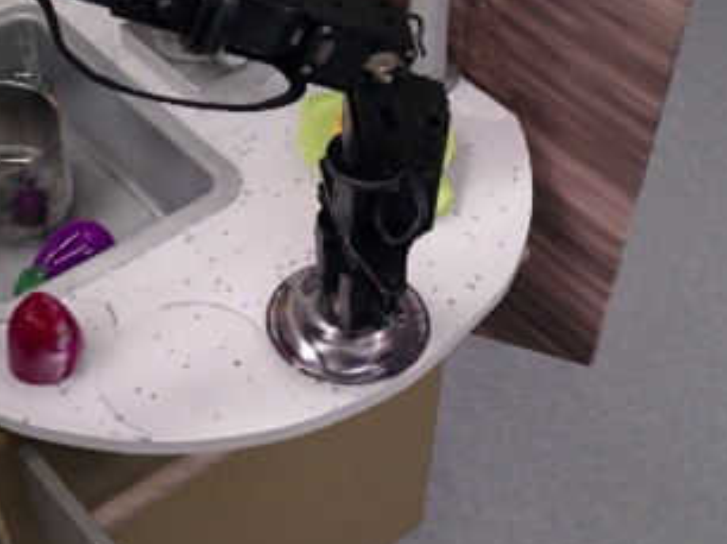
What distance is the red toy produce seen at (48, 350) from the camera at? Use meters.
0.647 m
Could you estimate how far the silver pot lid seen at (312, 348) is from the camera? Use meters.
0.671 m
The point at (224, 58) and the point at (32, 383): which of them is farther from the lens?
The point at (224, 58)
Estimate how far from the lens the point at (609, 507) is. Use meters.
1.258 m
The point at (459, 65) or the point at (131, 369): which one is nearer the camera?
The point at (131, 369)
